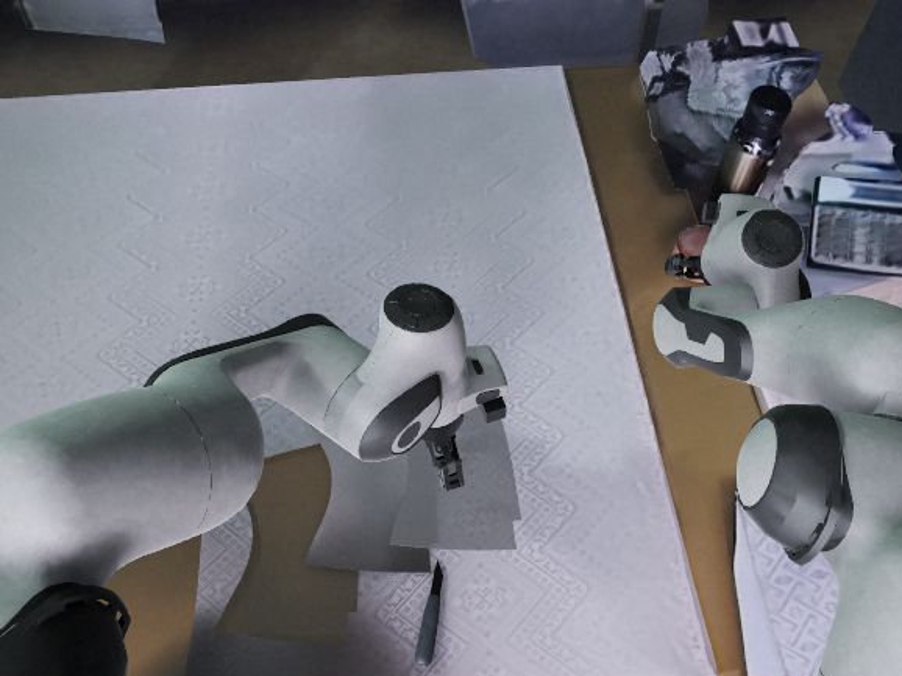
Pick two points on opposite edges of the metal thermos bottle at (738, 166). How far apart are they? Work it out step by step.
True size ≈ 7.7 cm
Opposite edges: (721, 159), (766, 179)
Size in the image = √((766 - 721)² + (179 - 159)²) = 49 px
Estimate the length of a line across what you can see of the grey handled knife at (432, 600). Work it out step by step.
True size ≈ 12.7 cm
Opposite edges: (422, 666), (439, 563)
Size in the image = √((439 - 422)² + (666 - 563)²) = 104 px
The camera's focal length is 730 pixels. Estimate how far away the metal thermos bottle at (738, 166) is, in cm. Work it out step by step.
Distance = focal length · true size / size in the image = 730 · 7.7 / 49 = 114.7 cm
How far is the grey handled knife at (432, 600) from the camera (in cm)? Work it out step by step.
Distance = focal length · true size / size in the image = 730 · 12.7 / 104 = 89.1 cm
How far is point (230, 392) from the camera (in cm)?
54.1
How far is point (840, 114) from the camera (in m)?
1.260
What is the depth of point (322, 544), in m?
0.965
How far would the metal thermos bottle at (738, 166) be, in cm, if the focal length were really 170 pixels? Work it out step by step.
Distance = focal length · true size / size in the image = 170 · 7.7 / 49 = 26.7 cm
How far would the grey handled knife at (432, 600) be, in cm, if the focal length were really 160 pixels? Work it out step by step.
Distance = focal length · true size / size in the image = 160 · 12.7 / 104 = 19.5 cm
